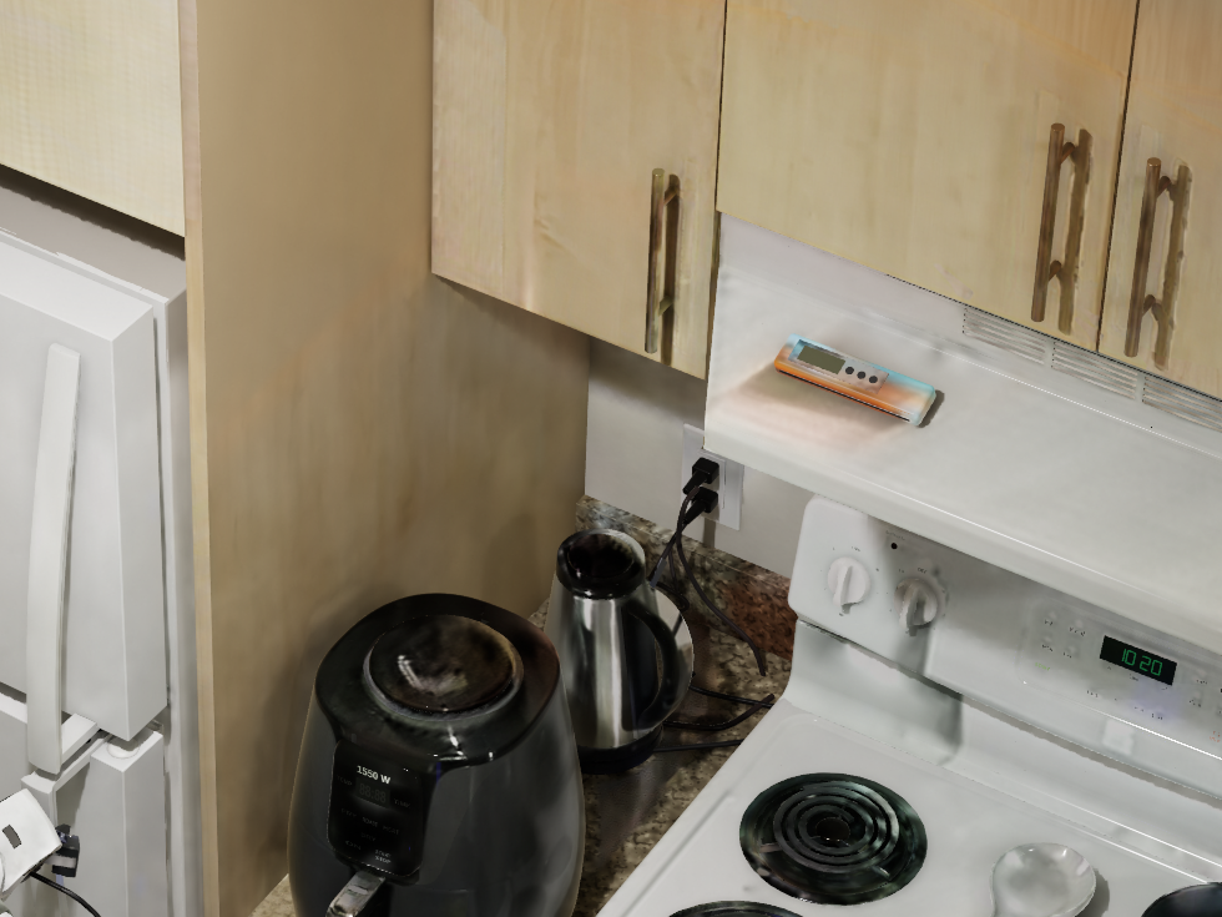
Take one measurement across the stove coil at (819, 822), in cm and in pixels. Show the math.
Actual span ≈ 12.5 cm
Opposite edges: (775, 813), (897, 840)
Span in pixels = √((897 - 775)² + (840 - 813)²) = 125 px
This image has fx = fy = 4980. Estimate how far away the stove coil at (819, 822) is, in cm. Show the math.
Distance = focal length × actual span / span in pixels = 4980 × 12.5 / 125 = 498.0 cm
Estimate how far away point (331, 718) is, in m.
4.737
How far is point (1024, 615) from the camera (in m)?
4.921
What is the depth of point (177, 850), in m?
4.865
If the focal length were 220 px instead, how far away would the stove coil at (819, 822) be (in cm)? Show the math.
Distance = focal length × actual span / span in pixels = 220 × 12.5 / 125 = 22.0 cm
